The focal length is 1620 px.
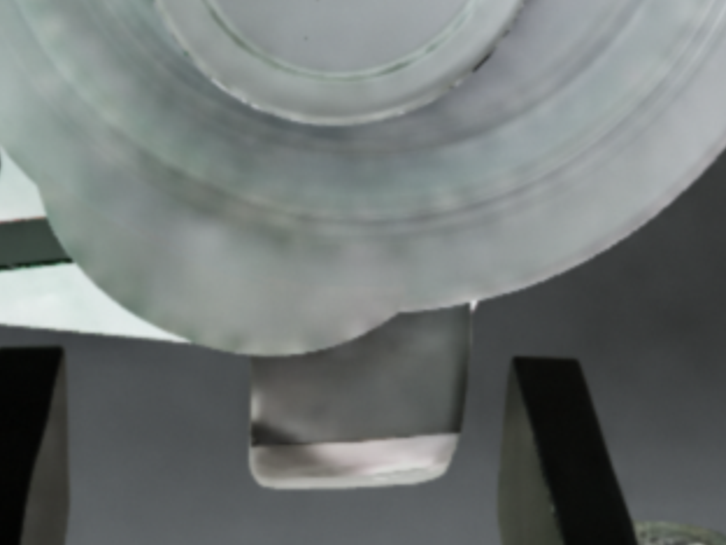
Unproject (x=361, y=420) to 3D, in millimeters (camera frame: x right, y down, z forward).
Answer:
(0, 16, 174)

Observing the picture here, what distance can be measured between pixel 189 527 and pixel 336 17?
29.5 cm

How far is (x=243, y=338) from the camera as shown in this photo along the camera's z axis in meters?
0.15

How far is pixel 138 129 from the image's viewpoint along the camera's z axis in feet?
0.47

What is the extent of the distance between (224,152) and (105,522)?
28.6 cm

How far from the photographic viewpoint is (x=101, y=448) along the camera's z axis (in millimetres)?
413

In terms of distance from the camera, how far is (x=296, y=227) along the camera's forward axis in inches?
5.83

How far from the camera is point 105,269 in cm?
14.8

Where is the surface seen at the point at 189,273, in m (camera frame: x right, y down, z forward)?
(-0.016, 0.000, 0.149)

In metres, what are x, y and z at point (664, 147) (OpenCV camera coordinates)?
(0.027, -0.011, 0.150)

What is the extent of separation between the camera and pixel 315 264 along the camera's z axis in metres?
0.15

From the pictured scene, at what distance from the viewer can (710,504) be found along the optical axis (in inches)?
16.66

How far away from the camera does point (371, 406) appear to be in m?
0.17

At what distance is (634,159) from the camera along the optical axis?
0.15m

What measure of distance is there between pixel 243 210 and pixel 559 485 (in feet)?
0.13
